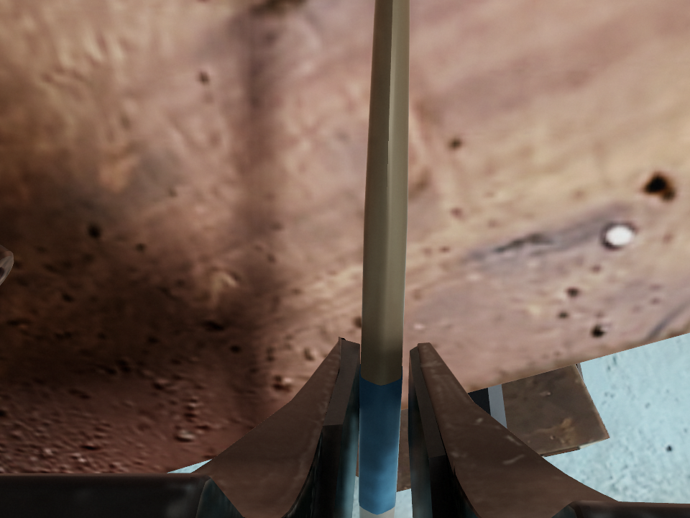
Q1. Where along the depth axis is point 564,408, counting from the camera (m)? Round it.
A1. About 0.72 meters.

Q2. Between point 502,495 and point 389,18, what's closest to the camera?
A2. Point 502,495.

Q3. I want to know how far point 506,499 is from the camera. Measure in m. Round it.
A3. About 0.07 meters.

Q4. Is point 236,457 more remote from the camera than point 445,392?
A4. No.

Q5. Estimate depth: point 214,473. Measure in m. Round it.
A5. About 0.08 meters.

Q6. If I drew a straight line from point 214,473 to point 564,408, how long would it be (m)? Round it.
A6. About 0.71 meters.

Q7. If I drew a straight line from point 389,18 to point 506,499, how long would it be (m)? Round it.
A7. About 0.07 meters.

